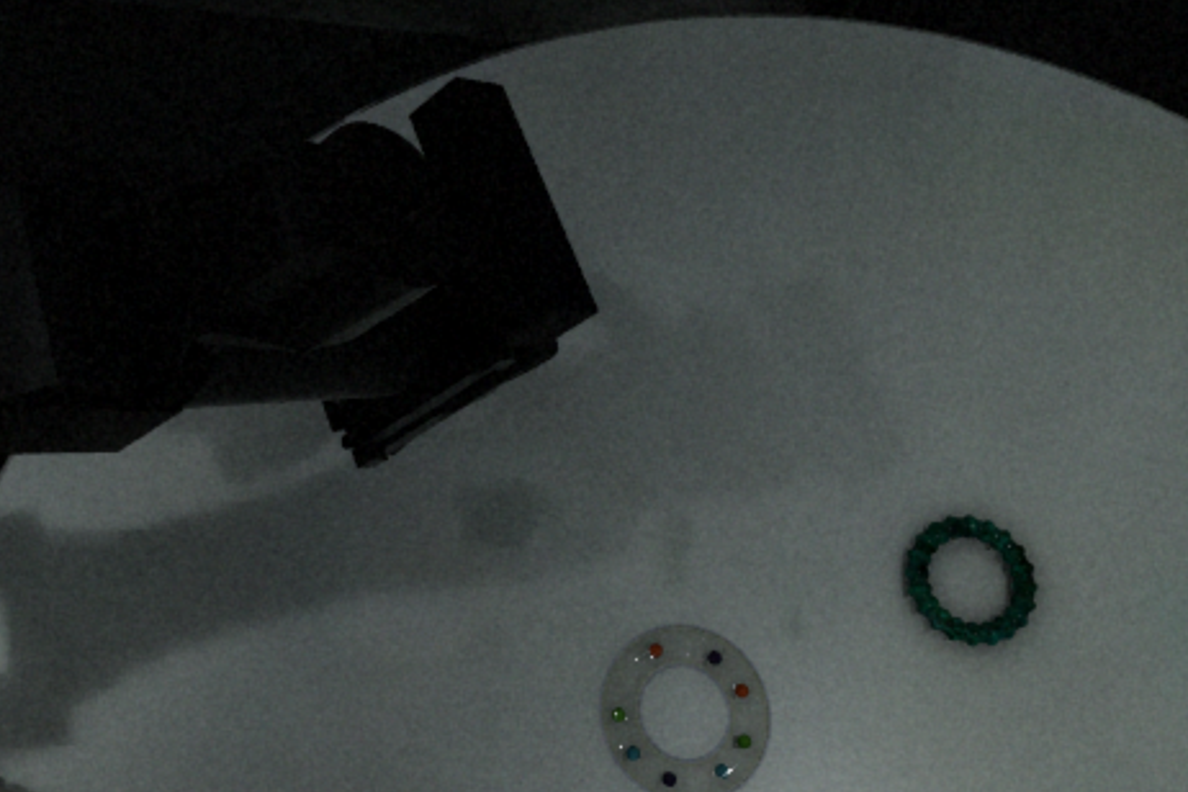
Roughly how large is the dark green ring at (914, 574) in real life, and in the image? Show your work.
Real size: about 6.2 cm
Opposite edges: (925, 619), (1015, 542)
Apparent size = sqrt((1015 - 925)^2 + (619 - 542)^2) = 118 px
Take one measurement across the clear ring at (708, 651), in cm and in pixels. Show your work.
Real size: about 8.2 cm
Opposite edges: (599, 713), (771, 713)
Apparent size = 771 - 599 = 172 px
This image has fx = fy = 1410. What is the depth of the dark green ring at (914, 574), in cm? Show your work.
Distance from the camera = focal length * real size / apparent size = 1410 * 6.2 / 118 = 74.1 cm
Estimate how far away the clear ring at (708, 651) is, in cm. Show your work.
Distance from the camera = focal length * real size / apparent size = 1410 * 8.2 / 172 = 67.2 cm
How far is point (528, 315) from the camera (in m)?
0.454
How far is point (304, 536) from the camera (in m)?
0.741
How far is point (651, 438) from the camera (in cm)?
75.4
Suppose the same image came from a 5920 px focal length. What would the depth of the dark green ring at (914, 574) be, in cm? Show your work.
Distance from the camera = focal length * real size / apparent size = 5920 * 6.2 / 118 = 311.1 cm
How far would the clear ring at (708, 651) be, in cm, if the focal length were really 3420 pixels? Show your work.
Distance from the camera = focal length * real size / apparent size = 3420 * 8.2 / 172 = 163.0 cm
